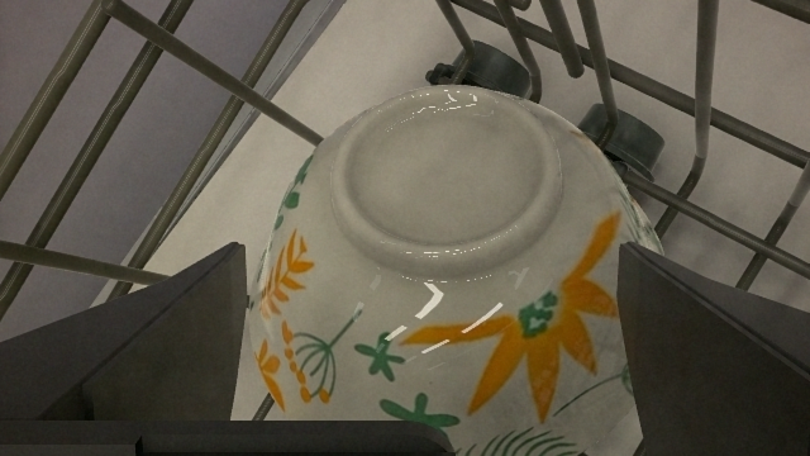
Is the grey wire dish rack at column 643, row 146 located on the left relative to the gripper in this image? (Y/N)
N

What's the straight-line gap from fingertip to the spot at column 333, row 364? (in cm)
About 5.4 cm.

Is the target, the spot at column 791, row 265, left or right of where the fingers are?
The spot at column 791, row 265? right.

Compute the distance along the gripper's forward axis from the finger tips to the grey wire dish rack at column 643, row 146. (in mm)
Around 117 mm to go.

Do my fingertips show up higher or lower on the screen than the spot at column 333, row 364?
The fingertips are higher in the camera image.

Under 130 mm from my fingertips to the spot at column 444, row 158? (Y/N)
Y

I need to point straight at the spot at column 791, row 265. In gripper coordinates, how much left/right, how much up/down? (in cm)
It's 10.7 cm right and 1.9 cm down.

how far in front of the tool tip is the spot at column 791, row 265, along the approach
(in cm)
Roughly 8.0 cm ahead of the tips.

